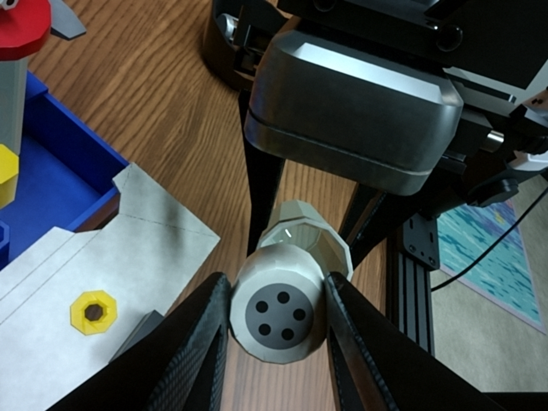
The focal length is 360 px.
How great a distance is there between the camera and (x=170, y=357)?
0.06 m

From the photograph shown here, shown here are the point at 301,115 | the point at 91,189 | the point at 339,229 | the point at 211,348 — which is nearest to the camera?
the point at 301,115

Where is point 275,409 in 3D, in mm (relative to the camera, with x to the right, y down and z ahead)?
(1, 166, 291)

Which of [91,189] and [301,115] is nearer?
[301,115]

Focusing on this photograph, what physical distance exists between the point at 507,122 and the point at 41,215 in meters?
0.27

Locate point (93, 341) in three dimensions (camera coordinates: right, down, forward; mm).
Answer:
(-92, 69, 182)

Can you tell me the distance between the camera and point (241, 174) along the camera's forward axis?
370 mm

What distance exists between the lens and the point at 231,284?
0.31m

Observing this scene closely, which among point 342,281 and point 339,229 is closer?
point 342,281

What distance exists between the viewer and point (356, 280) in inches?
15.97

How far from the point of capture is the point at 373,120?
67mm

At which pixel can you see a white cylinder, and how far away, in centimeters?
[292,291], 9.7 centimeters

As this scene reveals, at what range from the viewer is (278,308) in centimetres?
9.8

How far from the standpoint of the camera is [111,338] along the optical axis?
18.7 centimetres

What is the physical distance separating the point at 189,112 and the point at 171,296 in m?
0.21

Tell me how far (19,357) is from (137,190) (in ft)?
0.35

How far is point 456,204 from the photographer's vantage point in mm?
450

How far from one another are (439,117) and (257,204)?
0.309 ft
